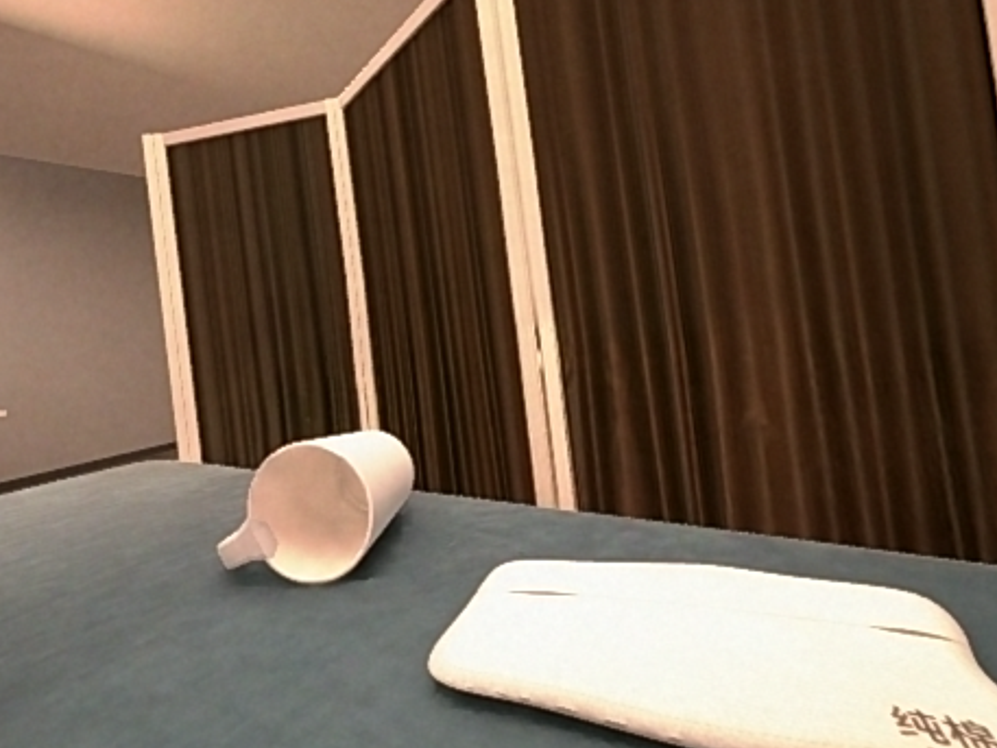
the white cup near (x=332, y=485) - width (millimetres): 80
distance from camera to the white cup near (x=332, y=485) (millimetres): 396
